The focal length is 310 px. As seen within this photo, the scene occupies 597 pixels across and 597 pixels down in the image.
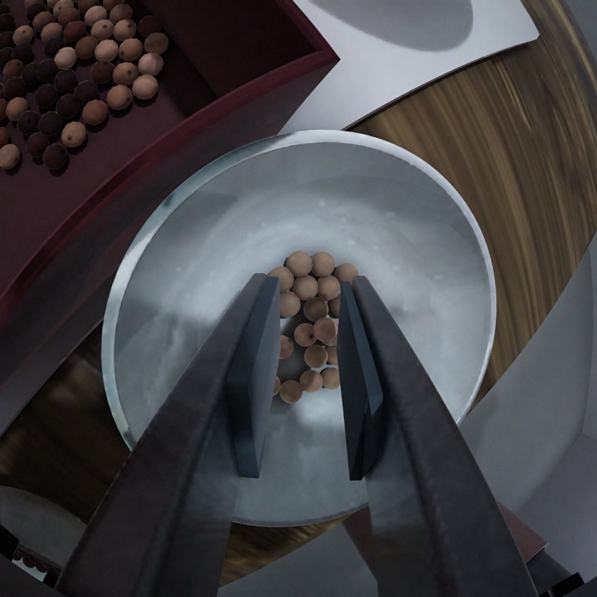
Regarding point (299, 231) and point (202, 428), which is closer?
point (202, 428)

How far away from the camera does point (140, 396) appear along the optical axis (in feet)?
0.219

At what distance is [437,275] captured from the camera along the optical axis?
9.8 centimetres

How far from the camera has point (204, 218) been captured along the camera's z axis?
0.229 ft

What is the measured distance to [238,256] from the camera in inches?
3.66

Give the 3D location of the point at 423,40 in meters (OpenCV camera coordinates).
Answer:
(0.055, -0.113, 0.095)

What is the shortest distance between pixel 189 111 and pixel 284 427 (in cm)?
11.2

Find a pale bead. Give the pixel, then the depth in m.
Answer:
(13, 155), 0.058 m

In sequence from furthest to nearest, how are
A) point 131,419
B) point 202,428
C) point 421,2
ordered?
point 421,2 > point 131,419 > point 202,428

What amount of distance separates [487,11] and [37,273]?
22.8 cm

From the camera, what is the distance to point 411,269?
0.103m

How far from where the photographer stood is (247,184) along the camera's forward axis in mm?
69

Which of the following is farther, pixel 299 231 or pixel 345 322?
pixel 299 231

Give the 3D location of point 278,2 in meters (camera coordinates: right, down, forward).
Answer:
(-0.003, -0.045, 0.032)

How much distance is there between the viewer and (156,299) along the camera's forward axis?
0.071 metres

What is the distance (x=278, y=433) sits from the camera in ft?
0.346

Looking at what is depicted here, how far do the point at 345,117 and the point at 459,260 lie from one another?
62 mm

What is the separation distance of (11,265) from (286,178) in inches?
3.59
